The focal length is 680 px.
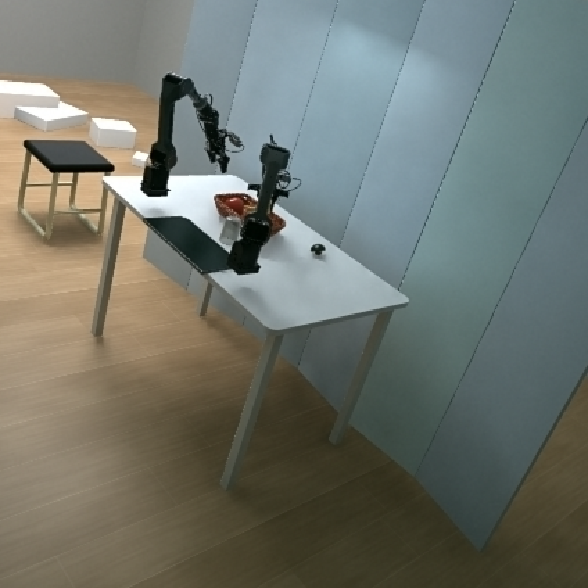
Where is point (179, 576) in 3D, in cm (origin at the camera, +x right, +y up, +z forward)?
(-36.0, -88.6, 216.5)

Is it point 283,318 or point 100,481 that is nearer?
point 283,318

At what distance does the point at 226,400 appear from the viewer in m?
2.996

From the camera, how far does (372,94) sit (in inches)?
110.30

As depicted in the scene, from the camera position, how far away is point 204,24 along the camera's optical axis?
3256mm

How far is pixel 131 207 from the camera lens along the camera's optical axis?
8.704ft

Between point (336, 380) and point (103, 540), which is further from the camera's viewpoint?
point (336, 380)

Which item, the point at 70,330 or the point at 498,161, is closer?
the point at 498,161

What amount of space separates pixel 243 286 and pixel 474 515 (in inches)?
49.97

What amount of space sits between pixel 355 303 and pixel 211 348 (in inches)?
42.22

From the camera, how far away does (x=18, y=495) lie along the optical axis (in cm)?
225.3

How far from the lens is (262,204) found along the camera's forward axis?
2.239m

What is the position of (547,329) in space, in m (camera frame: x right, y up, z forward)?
(0.866, -0.121, 2.347)

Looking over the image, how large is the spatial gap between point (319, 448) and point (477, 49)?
1683 mm

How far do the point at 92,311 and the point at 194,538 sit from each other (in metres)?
1.388

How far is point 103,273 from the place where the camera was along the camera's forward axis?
9.790 ft

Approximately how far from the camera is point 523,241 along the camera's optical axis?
2.405 metres
